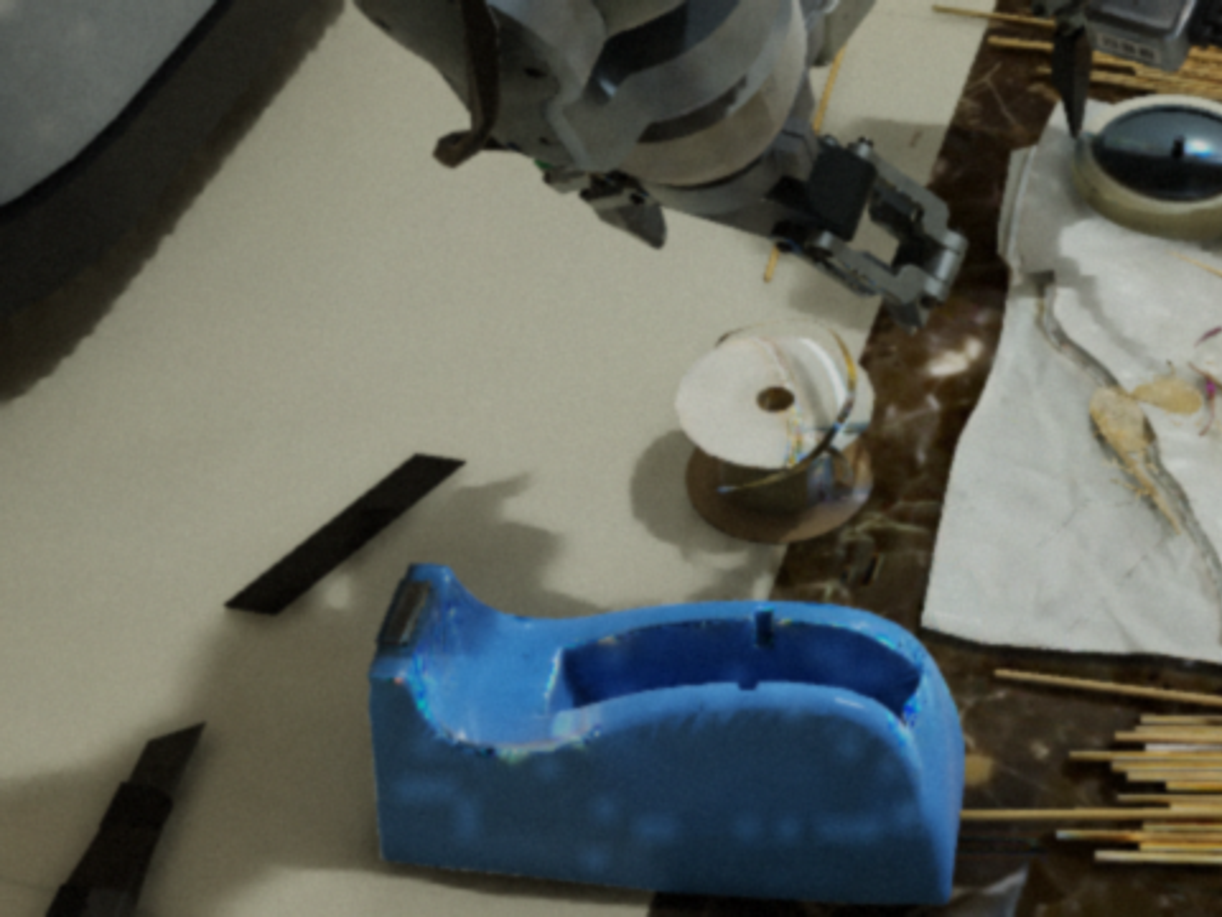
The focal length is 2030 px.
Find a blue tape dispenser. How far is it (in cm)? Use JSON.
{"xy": [866, 757], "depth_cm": 63.6}
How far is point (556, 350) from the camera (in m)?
0.886
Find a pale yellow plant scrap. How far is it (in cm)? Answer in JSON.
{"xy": [1154, 393], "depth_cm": 84.6}
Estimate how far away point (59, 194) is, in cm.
81.2
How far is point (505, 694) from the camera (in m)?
0.673
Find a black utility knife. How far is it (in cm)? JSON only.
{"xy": [115, 882], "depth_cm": 68.0}
